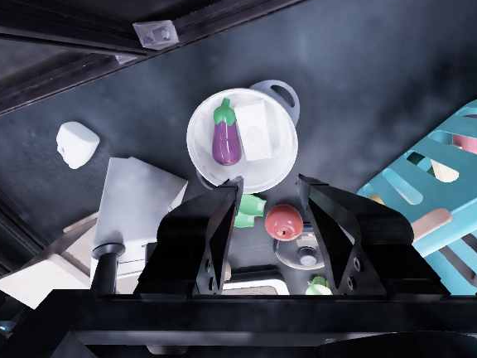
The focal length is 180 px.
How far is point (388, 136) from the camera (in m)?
0.227
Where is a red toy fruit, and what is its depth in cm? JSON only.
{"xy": [277, 222], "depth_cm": 25.3}
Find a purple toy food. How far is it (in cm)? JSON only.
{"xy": [224, 131], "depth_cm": 20.5}
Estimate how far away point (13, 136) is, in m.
0.276
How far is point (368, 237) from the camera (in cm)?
6.8
